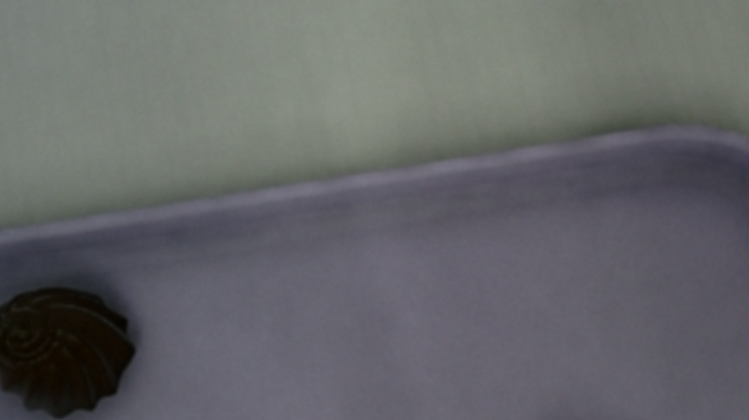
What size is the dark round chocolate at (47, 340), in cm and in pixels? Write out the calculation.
Actual size ≈ 3.0 cm
Edge pixels: (0, 306), (117, 392)
Size in pixels = √((117 − 0)² + (392 − 306)²) = 145 px
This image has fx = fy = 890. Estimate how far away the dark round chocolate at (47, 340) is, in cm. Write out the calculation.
Depth = focal length × actual size / size in pixels = 890 × 3.0 / 145 = 18.4 cm
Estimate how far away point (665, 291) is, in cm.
21.4
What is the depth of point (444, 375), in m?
0.208
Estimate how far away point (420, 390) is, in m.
0.207
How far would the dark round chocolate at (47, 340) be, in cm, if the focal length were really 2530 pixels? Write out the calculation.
Depth = focal length × actual size / size in pixels = 2530 × 3.0 / 145 = 52.3 cm
